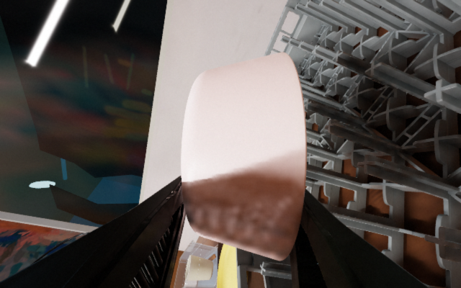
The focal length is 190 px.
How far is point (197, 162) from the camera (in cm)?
7.2
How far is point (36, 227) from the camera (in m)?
1.04
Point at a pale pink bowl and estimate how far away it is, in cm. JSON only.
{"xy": [266, 176], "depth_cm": 6.6}
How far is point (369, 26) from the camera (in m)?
0.26
